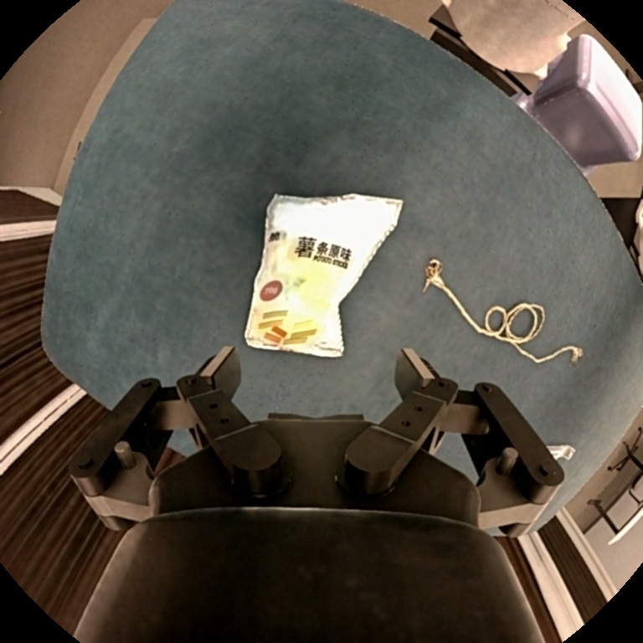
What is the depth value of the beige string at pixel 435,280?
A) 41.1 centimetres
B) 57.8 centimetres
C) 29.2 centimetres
C)
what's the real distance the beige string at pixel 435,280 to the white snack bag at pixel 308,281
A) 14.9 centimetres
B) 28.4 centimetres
A)
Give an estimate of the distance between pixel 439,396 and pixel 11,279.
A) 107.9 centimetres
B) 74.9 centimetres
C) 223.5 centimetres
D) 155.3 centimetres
A)
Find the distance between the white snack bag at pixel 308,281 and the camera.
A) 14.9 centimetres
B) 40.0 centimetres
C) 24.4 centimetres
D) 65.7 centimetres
C)
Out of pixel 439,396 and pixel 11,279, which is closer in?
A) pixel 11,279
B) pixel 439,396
B)
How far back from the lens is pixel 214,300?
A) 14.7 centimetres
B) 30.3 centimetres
B)
